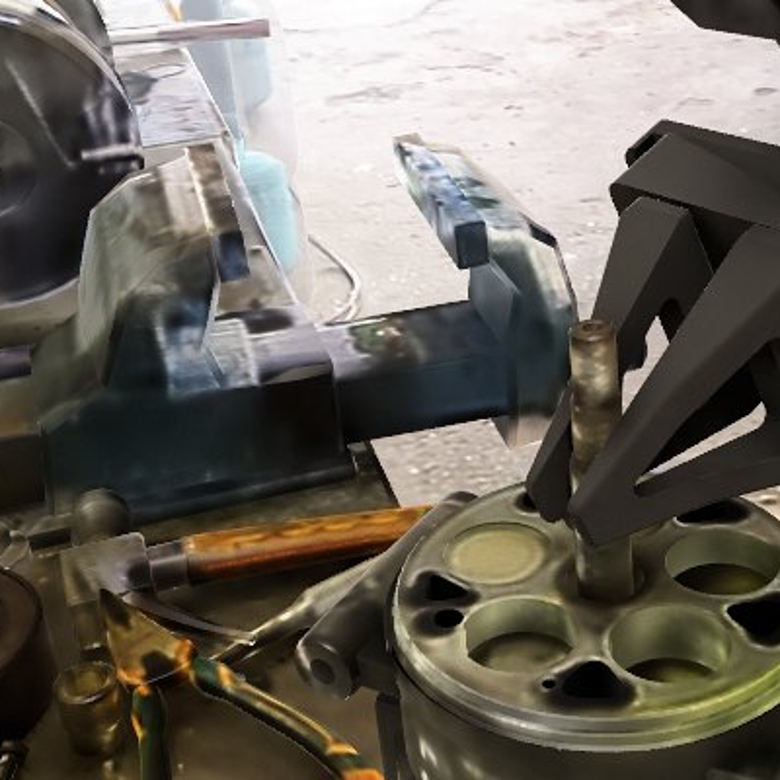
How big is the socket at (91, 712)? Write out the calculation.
True size ≈ 3.5 cm
Edges: (79, 663), (102, 754)
Size in pixels = √((102 - 79)² + (754 - 663)²) = 94 px
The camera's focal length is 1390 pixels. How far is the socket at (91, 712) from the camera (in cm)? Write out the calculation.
Depth = focal length × true size / size in pixels = 1390 × 3.5 / 94 = 51.8 cm
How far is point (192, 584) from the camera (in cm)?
59.1
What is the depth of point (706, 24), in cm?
32.4
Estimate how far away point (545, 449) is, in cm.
33.0
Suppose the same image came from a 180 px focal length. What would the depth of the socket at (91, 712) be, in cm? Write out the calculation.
Depth = focal length × true size / size in pixels = 180 × 3.5 / 94 = 6.7 cm
